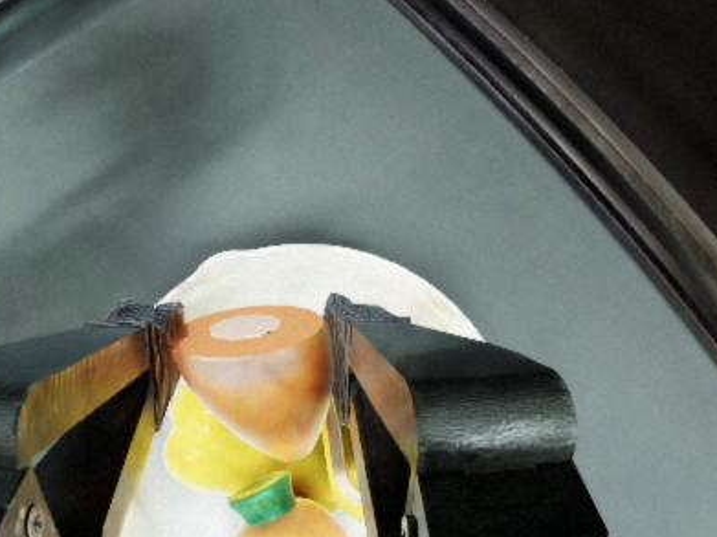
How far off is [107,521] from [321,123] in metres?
0.170

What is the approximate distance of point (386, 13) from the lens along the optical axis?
0.249 meters

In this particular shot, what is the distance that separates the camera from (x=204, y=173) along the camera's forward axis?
0.228 meters

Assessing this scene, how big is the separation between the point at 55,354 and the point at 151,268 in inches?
5.22

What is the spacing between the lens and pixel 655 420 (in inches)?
7.69

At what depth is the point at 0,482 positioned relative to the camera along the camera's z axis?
64 mm

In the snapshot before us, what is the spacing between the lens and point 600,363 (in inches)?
7.96

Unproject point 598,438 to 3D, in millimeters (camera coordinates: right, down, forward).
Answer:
(78, 56, 195)

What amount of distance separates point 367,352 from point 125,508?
0.053 metres

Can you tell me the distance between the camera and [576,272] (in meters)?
0.212

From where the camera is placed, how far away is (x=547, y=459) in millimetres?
72

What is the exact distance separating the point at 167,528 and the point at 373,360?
0.124m

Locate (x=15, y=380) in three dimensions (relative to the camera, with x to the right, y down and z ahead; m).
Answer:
(-0.043, 0.015, 0.072)

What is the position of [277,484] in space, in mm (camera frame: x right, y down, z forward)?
(-20, 56, 158)

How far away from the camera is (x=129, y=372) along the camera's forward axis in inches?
4.24

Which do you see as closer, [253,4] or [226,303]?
[226,303]

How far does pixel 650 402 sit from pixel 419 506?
15.9cm

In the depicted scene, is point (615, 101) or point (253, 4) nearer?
point (615, 101)

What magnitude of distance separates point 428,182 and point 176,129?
0.097 meters

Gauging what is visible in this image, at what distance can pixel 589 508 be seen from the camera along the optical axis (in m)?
0.064

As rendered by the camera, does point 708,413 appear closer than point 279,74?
Yes
